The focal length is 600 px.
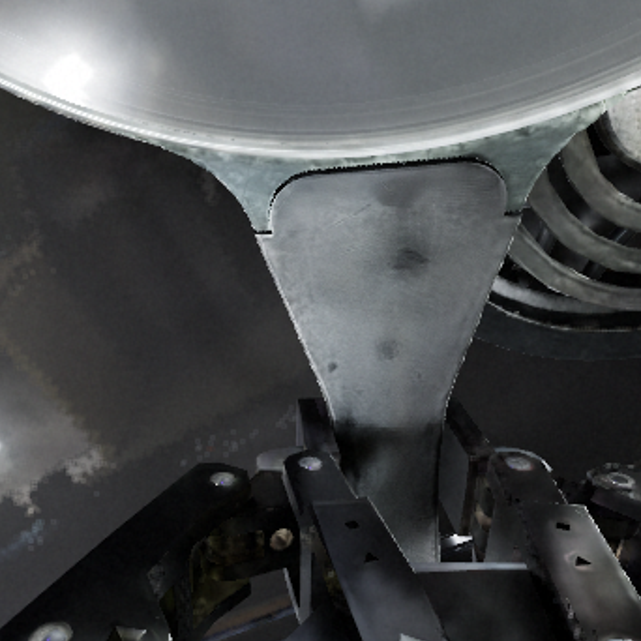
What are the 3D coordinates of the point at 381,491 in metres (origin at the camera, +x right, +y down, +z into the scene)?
(0.015, 0.046, 0.153)

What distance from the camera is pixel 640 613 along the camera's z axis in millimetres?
78

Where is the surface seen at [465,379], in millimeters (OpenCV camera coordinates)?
(52, 25, 224)

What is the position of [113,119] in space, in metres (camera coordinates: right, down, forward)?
(-0.039, -0.036, 0.115)

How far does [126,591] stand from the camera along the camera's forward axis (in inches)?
3.18

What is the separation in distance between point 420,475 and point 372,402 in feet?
0.08

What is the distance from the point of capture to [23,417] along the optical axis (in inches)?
8.73

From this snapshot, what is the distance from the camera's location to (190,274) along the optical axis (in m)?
0.20

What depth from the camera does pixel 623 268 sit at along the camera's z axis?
0.649 ft

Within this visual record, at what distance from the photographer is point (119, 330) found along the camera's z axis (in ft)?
0.68

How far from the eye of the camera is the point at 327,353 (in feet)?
0.48

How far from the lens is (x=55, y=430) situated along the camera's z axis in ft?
0.74

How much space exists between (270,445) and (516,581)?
0.490 feet

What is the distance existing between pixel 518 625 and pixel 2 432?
0.690 feet

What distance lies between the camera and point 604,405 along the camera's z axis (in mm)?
232

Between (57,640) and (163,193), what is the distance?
0.14 metres
